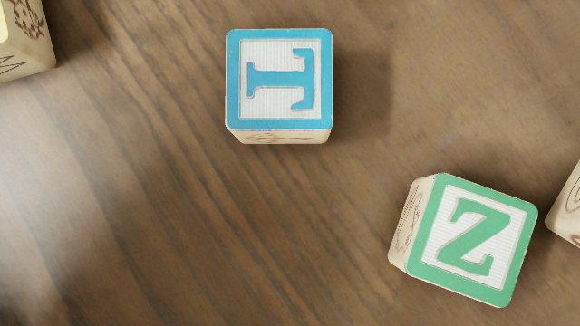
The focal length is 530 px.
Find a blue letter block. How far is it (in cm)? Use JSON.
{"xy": [264, 85], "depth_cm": 15.0}
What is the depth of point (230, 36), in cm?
15.1
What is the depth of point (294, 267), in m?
0.175
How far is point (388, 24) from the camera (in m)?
0.181
